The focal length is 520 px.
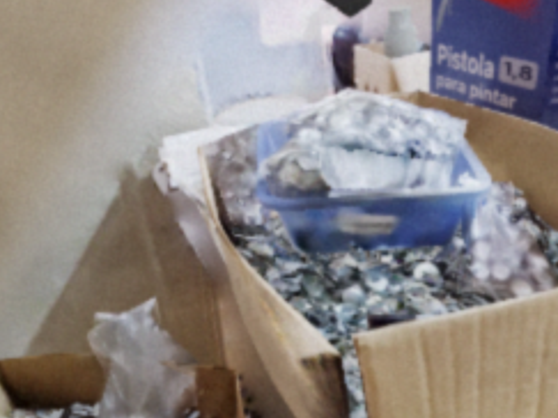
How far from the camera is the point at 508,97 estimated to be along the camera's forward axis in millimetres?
545

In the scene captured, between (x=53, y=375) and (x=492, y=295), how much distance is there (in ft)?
1.539

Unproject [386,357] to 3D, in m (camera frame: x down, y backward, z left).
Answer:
(0.077, -0.274, -0.055)

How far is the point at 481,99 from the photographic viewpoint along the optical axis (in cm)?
58.0

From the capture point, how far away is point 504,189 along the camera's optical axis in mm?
459

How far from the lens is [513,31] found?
1.692 feet

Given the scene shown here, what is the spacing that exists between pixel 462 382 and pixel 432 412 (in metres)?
0.023

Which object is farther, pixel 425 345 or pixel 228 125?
pixel 228 125

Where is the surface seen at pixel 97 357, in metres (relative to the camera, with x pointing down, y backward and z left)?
(0.158, -0.544, 0.194)

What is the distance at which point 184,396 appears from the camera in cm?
55.4

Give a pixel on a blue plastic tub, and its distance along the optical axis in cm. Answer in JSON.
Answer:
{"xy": [363, 228], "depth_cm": 41.7}

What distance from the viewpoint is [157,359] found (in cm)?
54.6

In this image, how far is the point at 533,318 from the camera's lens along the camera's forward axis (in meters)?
0.279

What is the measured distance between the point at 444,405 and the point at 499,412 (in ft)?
0.131

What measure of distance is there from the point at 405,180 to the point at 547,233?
136mm

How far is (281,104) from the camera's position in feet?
2.941

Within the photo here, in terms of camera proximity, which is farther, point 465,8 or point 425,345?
point 465,8

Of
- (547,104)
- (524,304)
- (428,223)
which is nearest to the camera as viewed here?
(524,304)
